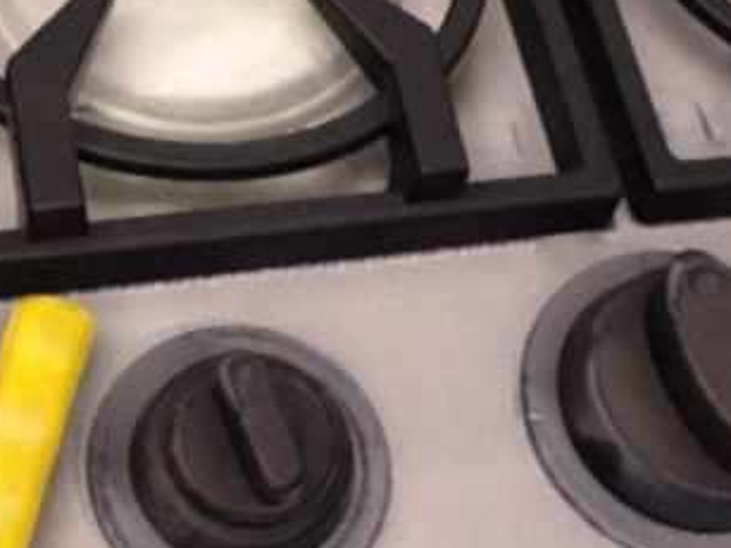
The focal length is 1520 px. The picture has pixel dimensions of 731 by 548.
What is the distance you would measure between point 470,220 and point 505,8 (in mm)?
55

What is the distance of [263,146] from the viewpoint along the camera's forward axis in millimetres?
257

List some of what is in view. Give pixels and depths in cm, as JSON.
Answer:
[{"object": "stove knob", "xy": [696, 375], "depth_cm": 24.5}]

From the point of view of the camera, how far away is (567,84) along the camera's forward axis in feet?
0.93

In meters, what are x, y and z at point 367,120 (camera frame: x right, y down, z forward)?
(0.000, -0.026, 0.264)

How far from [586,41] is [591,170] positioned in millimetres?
32

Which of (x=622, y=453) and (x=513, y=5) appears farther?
(x=513, y=5)

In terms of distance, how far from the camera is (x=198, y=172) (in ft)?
0.83

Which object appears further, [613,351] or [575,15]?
[575,15]

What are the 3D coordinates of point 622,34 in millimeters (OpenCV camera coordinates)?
(48, -45, 290)

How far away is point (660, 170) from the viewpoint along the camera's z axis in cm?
27.7

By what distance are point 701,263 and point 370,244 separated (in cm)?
5.5

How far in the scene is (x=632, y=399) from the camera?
0.25 meters

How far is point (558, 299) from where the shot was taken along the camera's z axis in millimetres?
270

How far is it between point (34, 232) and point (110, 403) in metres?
0.03

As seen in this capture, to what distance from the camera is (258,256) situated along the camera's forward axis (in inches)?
10.17

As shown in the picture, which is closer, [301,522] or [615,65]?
[301,522]

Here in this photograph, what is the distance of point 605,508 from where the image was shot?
25.3 cm
